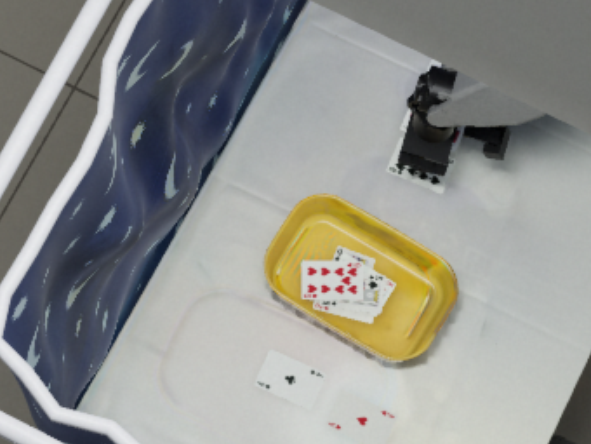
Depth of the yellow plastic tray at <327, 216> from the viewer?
Approximately 3.1m

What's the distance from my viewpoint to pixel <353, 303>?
Approximately 3.1m

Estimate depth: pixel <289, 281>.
Approximately 3.1m

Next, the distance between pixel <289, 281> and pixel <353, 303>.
Approximately 0.1m

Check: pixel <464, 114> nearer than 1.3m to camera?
No

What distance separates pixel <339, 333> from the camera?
Approximately 3.1m

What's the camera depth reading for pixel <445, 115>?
Approximately 2.9m

